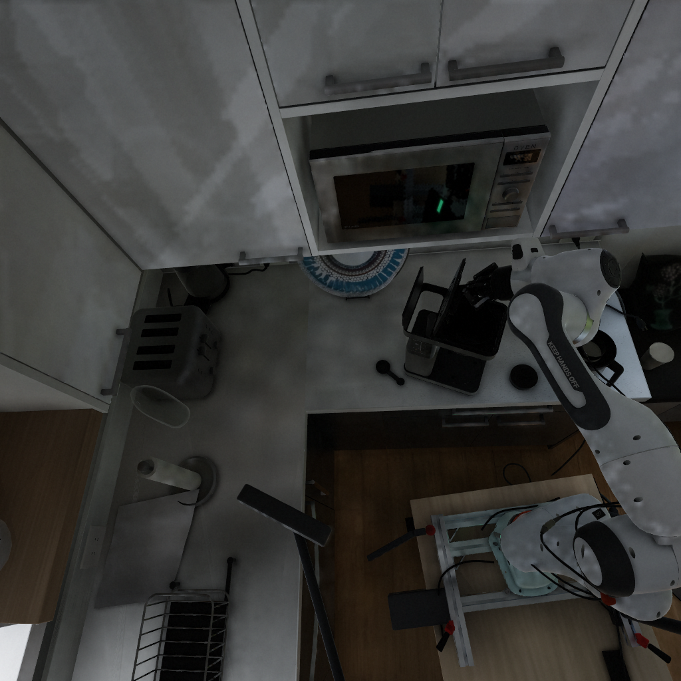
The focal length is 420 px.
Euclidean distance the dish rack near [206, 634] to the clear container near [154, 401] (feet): 2
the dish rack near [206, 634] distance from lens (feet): 4
